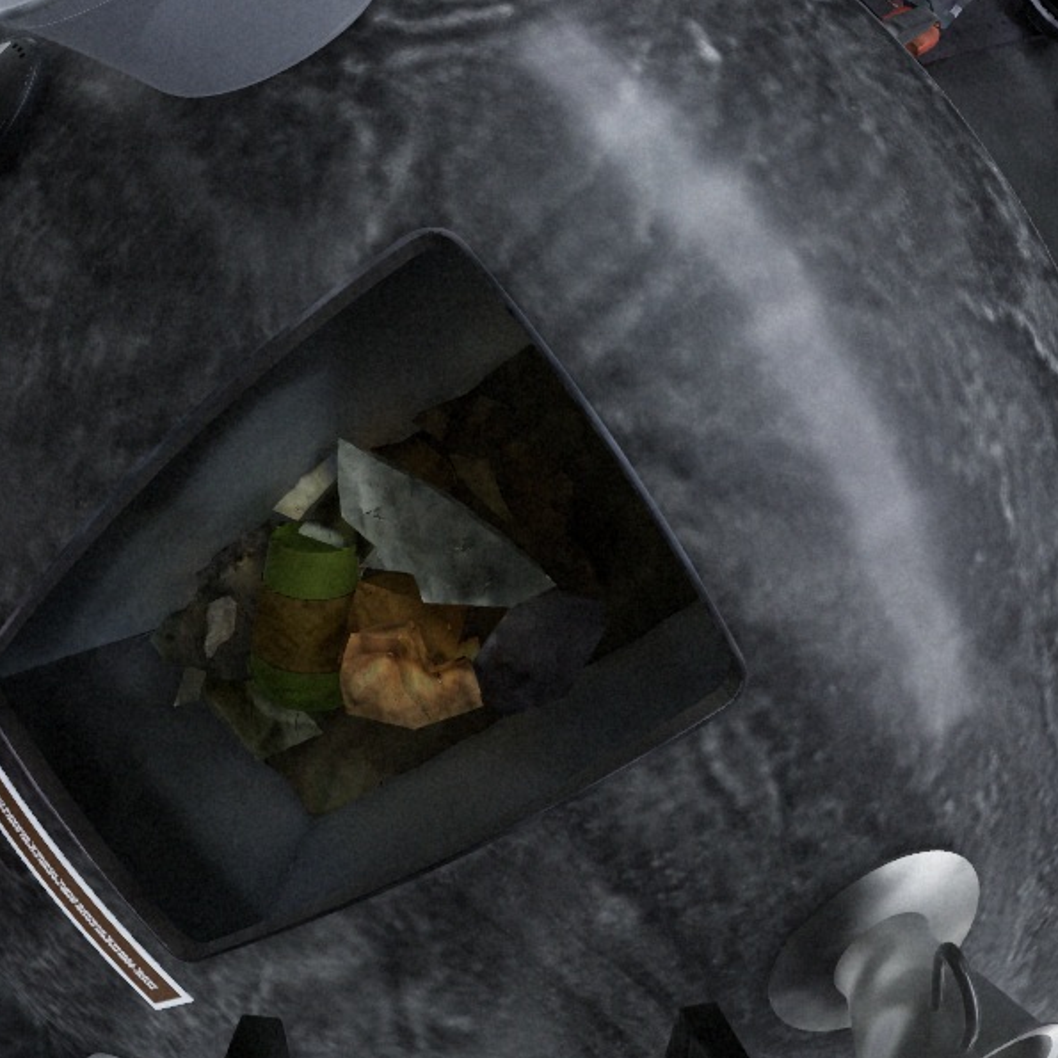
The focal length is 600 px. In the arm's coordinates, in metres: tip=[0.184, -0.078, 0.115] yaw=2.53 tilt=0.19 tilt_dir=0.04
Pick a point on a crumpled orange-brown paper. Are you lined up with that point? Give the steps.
Crumpled orange-brown paper: pixel (379, 660)
Where the gripper would land: (506, 829)
Offset right in the image ≈ -0.083 m
Offset up in the image ≈ -0.007 m (as if seen from straight overhead; perspective puts the point's pixel above the landing spot)
Image right, in the arm's axes = (cos(yaw), sin(yaw)) = (cos(2.53), sin(2.53)) = (-0.819, 0.574)
Image up, in the arm's axes = (-sin(yaw), cos(yaw)) = (-0.574, -0.819)
Move = offset right × image right + offset up × image up = -0.083 × (-0.819, 0.574) + (-0.007) × (-0.574, -0.819) = (0.072, -0.042) m
New position = tip + move = (0.184, -0.078) + (0.072, -0.042) = (0.256, -0.120) m
Length of the move = √(0.072² + (-0.042)²) = 0.083 m
Lined up (within 0.02 m)? 0.083 ≥ 0.02, so no
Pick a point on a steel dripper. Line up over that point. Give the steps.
Steel dripper: pixel (916, 971)
Where the gripper would land: (506, 829)
Offset right in the image ≈ 0.134 m
Offset up in the image ≈ -0.037 m
Image right, in the arm's axes = (cos(yaw), sin(yaw)) = (cos(2.53), sin(2.53)) = (-0.819, 0.574)
Image up, in the arm's axes = (-sin(yaw), cos(yaw)) = (-0.574, -0.819)
Move = offset right × image right + offset up × image up = 0.134 × (-0.819, 0.574) + (-0.037) × (-0.574, -0.819) = (-0.089, 0.107) m
New position = tip + move = (0.184, -0.078) + (-0.089, 0.107) = (0.095, 0.029) m
Length of the move = √((-0.089)² + 0.107²) = 0.139 m
Lined up before the move (within 0.02 m)? 0.139 ≥ 0.02, so no
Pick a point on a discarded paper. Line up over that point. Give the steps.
Discarded paper: pixel (370, 486)
Where the gripper would land: (506, 829)
Offset right in the image ≈ -0.083 m
Offset up in the image ≈ 0.093 m
Image right, in the arm's axes = (cos(yaw), sin(yaw)) = (cos(2.53), sin(2.53)) = (-0.819, 0.574)
Image up, in the arm's axes = (-sin(yaw), cos(yaw)) = (-0.574, -0.819)
Move = offset right × image right + offset up × image up = -0.083 × (-0.819, 0.574) + 0.093 × (-0.574, -0.819) = (0.015, -0.124) m
New position = tip + move = (0.184, -0.078) + (0.015, -0.124) = (0.199, -0.202) m
Length of the move = √(0.015² + (-0.124)²) = 0.125 m
Lined up before the move (within 0.02 m)? 0.125 ≥ 0.02, so no
